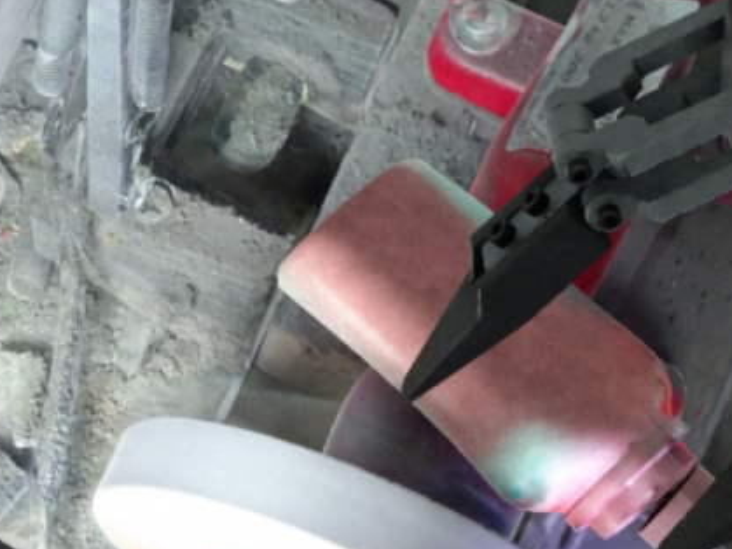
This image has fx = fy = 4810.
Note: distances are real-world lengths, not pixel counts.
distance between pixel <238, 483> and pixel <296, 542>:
0.8 inches
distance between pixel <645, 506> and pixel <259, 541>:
3.7 inches
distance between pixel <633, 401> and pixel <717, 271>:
3.9 inches
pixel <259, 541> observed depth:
44.2 inches
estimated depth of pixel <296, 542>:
43.7 inches
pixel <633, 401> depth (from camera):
44.6 inches
